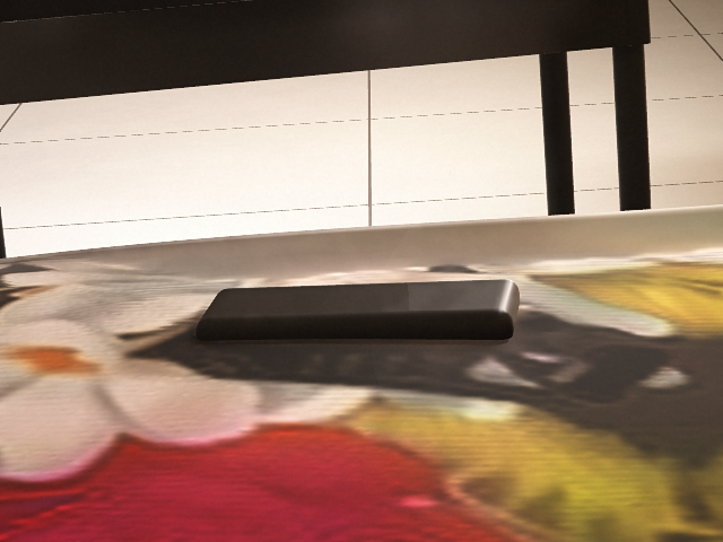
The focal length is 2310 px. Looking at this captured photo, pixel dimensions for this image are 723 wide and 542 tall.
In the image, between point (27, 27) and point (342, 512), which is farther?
point (27, 27)

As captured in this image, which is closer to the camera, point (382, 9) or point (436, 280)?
point (436, 280)

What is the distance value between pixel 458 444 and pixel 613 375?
80 millimetres

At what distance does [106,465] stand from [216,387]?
2.77 inches

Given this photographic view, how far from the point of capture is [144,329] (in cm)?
81.0

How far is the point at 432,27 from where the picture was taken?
1024 millimetres

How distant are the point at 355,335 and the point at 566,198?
1.514 feet

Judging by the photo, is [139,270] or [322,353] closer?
[322,353]

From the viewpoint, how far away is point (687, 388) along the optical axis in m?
0.722

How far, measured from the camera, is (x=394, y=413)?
710 mm

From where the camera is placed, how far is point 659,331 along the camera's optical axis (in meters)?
0.783

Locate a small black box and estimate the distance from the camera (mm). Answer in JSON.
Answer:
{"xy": [495, 308], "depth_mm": 782}

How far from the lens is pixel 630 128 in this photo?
1048mm

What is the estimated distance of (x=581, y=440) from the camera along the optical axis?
2.225ft

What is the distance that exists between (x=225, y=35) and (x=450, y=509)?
1.408 feet

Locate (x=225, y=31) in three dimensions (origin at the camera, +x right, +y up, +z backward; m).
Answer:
(-0.060, 0.105, -1.014)

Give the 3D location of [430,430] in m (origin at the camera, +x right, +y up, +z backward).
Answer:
(0.021, -0.048, -0.693)

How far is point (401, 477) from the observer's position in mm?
656
